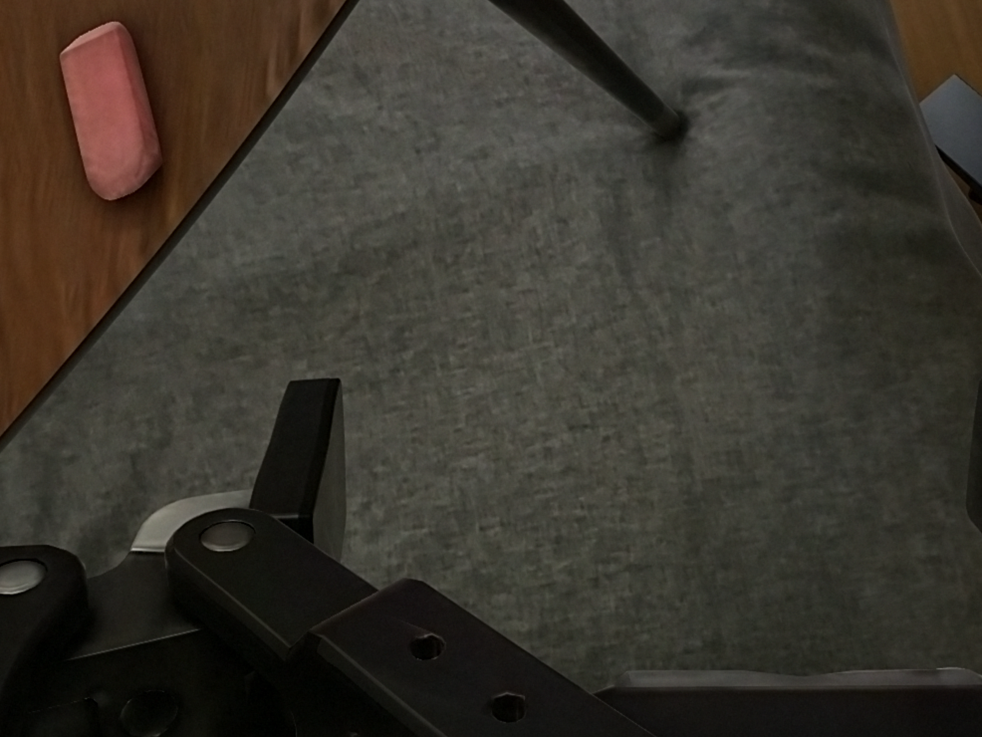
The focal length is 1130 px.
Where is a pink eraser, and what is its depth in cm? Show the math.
Position in the image: (96, 97)
Opposite edges: (73, 120), (149, 101)
Size in the image = √((149 - 73)² + (120 - 101)²) = 78 px
Physical size ≈ 2.2 cm
Depth = focal length · physical size / size in the image = 1130 · 2.2 / 78 = 31.9 cm
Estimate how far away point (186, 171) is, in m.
0.33
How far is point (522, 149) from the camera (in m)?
0.83
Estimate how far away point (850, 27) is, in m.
0.87
